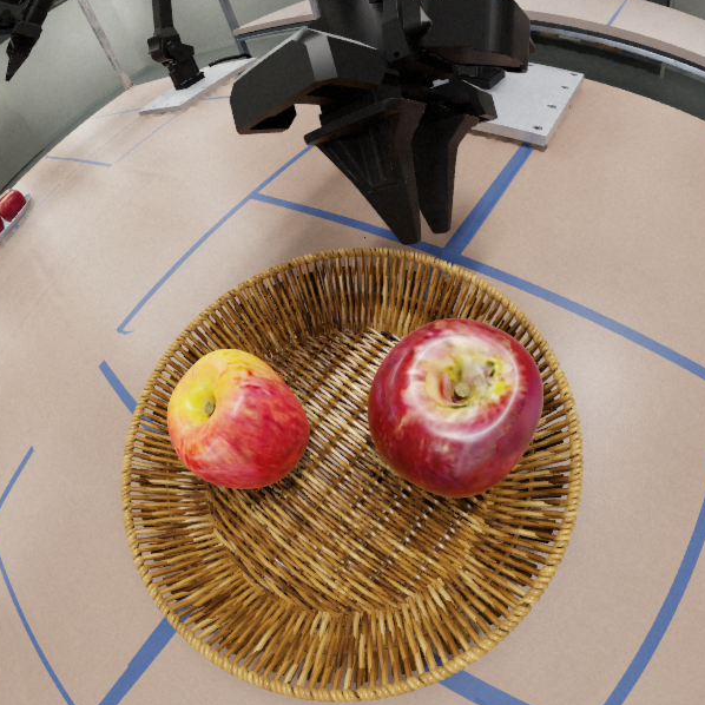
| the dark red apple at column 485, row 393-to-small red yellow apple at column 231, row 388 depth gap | 24 mm. |
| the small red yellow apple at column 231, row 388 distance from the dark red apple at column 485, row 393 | 107 mm. |
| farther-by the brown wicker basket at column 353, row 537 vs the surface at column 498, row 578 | 48 mm. |
